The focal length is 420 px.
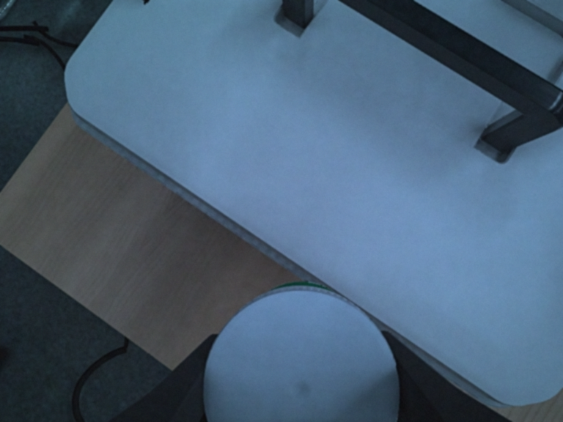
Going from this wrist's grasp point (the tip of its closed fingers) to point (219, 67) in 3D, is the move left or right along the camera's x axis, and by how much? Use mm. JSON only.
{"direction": "left", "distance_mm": 30}

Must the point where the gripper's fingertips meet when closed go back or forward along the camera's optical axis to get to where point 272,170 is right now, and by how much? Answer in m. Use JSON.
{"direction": "forward", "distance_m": 0.055}

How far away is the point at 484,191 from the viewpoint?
0.163 meters

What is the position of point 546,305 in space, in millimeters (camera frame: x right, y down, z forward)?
(99, 36, 158)

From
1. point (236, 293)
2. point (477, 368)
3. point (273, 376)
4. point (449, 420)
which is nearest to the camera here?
point (449, 420)

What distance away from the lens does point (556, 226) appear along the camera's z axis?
0.529 ft

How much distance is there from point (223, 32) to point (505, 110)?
12.0 centimetres

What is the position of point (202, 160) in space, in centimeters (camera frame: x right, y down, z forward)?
(-3.1, -2.0, 16.8)

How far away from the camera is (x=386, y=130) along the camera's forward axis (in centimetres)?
16.7

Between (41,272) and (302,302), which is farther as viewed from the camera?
(41,272)

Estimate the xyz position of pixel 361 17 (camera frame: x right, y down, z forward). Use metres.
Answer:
(0.033, -0.080, 0.175)

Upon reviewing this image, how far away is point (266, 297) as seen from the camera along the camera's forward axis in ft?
0.291

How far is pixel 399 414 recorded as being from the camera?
0.096 m

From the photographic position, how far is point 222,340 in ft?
0.288

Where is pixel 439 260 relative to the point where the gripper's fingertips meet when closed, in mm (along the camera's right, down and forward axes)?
(56, -18, 49)

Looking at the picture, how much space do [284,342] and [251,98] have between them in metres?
0.111

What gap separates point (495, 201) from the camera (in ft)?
0.534

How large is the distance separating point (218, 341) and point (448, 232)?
10.9 cm

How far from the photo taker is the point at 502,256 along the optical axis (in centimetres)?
16.1

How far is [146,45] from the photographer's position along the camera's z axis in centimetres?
17.4

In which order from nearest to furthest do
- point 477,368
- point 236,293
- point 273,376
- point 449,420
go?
point 449,420 < point 273,376 < point 477,368 < point 236,293

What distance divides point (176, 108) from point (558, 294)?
0.537 feet

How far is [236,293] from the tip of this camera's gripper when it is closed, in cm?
19.9

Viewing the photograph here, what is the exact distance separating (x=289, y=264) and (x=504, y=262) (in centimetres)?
8.3

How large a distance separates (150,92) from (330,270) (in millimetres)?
102

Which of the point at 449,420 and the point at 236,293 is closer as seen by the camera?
the point at 449,420

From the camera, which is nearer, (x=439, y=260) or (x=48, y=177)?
(x=439, y=260)
